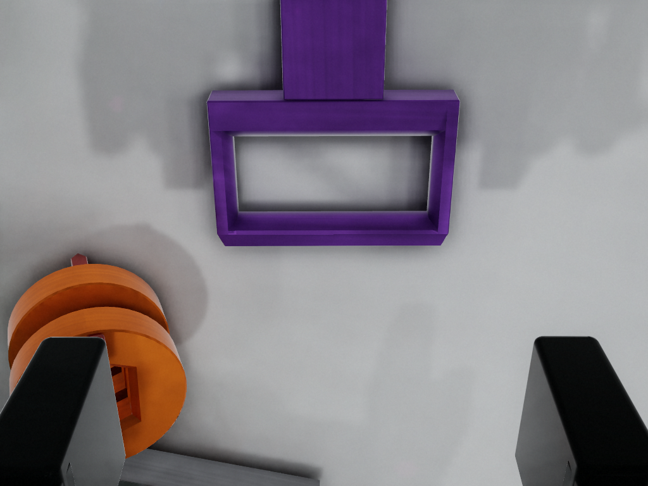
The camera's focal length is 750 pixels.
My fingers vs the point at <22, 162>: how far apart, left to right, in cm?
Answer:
My estimate is 5.2cm left.
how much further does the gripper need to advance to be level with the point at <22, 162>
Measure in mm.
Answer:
That'd be 56mm.
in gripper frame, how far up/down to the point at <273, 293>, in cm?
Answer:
Move the gripper 2.0cm down.
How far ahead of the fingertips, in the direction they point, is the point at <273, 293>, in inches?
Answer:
2.2in along the approach axis.
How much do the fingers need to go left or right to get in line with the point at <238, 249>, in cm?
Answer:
Around 1.6cm left.
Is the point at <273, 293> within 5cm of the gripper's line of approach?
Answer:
yes
